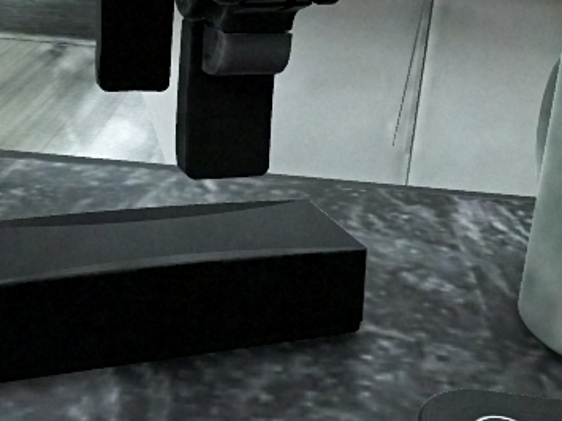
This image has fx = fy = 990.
How far does the spot at pixel (247, 242) lie from the point of view of this shot? Tell me briefly. 290 mm or so.
Which is at less depth: the black oblong block at (98, 266) or the spot at pixel (239, 13)? Tell me briefly. It looks like the spot at pixel (239, 13) is nearer.
Please compare the spot at pixel (108, 323) and the spot at pixel (247, 24) and say which is nearer to the camera. Tell me briefly. the spot at pixel (247, 24)
What's the depth of the spot at pixel (119, 35) in this frame? Tell me briefly. Around 299 mm.
what depth is the spot at pixel (124, 73) at
Tell me briefly. Looks like 303 mm.
What's the distance from my viewpoint to the spot at pixel (75, 220)? Tell me briefly. About 294 mm.
how far is the spot at pixel (247, 24) from the black oblong block at (98, 266) in real life
Tell me briefly. About 86 mm apart.
